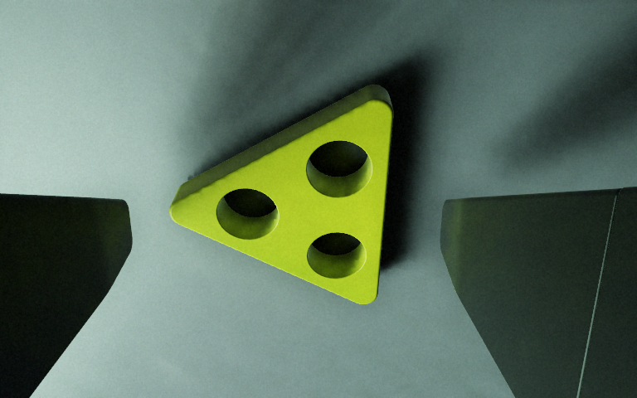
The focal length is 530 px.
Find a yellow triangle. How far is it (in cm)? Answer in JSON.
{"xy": [274, 167], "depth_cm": 10.4}
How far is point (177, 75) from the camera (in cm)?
10.4
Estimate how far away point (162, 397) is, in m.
0.158
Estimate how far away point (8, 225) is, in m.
0.070
